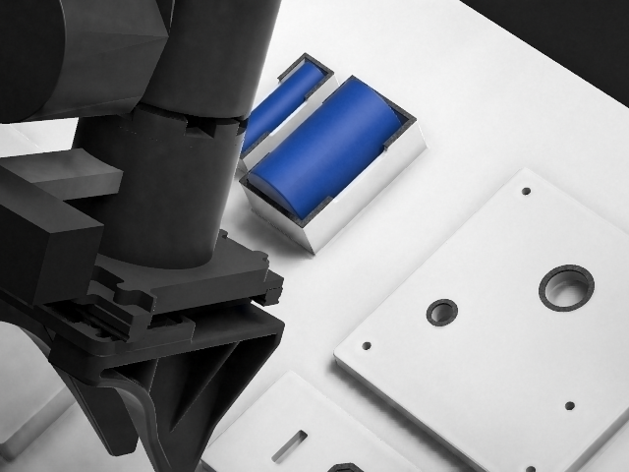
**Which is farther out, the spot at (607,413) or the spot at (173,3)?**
The spot at (607,413) lies farther out.

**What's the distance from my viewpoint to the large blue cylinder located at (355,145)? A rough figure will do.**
It's about 115 cm away.

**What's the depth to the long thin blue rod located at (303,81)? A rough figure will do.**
Its depth is about 119 cm.

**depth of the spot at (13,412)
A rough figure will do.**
Around 113 cm.

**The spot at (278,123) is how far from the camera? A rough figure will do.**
That's 119 cm.

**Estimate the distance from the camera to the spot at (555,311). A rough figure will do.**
The depth is 110 cm.

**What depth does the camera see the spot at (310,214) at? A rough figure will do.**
About 114 cm.

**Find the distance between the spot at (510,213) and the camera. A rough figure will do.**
113 cm.

